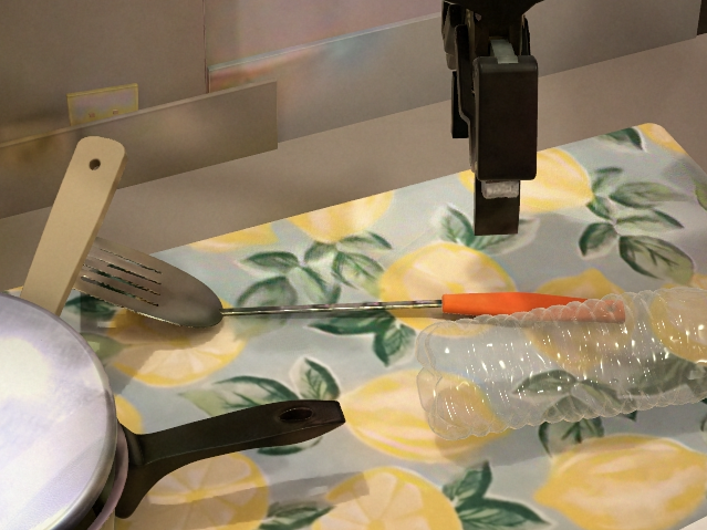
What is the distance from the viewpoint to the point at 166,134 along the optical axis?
2.45 metres

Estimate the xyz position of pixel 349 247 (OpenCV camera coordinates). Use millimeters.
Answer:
(-3, -10, 1215)

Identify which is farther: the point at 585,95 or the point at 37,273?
the point at 585,95

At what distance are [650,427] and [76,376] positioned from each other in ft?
0.99

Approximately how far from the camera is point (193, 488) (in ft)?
3.50

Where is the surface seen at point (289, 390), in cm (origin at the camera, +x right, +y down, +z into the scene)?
(-3.4, 6.6, 112.2)

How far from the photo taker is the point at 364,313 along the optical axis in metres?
1.17

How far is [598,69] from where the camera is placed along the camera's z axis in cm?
268.1

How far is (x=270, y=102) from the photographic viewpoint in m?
2.49

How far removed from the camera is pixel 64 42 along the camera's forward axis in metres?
2.34

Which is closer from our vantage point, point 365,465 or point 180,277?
point 365,465

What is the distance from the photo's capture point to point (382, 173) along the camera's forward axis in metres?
2.50

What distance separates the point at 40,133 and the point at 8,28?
14.9 cm

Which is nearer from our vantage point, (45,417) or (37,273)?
(45,417)

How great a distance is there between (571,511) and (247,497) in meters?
0.16

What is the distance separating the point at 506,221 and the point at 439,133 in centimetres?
154.8

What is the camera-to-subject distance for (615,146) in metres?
1.29

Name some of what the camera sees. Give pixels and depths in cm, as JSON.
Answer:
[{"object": "beige utensil handle", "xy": [53, 280], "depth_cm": 106.0}, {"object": "clear plastic water bottle", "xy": [466, 381], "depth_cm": 105.4}, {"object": "orange handled spatula", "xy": [195, 303], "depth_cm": 116.2}]
